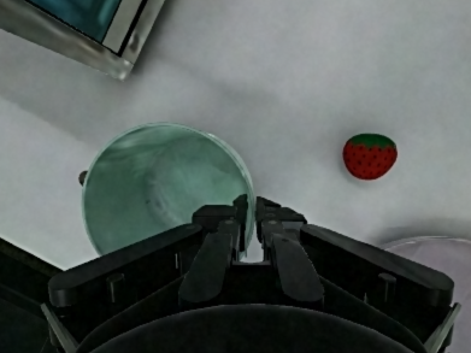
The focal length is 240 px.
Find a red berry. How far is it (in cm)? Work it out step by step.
Position in the image: (363, 158)
Opposite edges: (369, 133), (369, 180)
Span in the image = 180 - 133 = 47 px
Actual span ≈ 4.2 cm
Depth = focal length · actual span / span in the image = 240 · 4.2 / 47 = 21.4 cm
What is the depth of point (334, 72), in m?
0.231
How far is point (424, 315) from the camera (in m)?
0.071
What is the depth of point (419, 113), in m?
0.234
